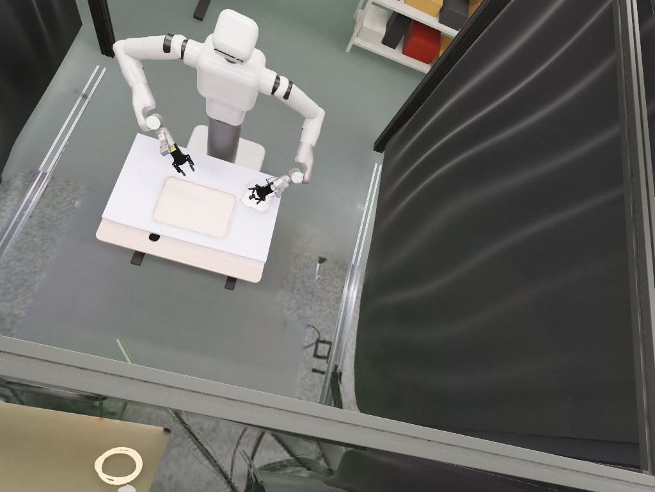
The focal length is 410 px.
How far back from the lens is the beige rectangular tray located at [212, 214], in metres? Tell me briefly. Maybe 2.10 metres.
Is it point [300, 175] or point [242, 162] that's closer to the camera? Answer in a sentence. Point [300, 175] is closest.
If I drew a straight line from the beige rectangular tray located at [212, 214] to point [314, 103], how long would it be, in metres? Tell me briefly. approx 0.76 metres
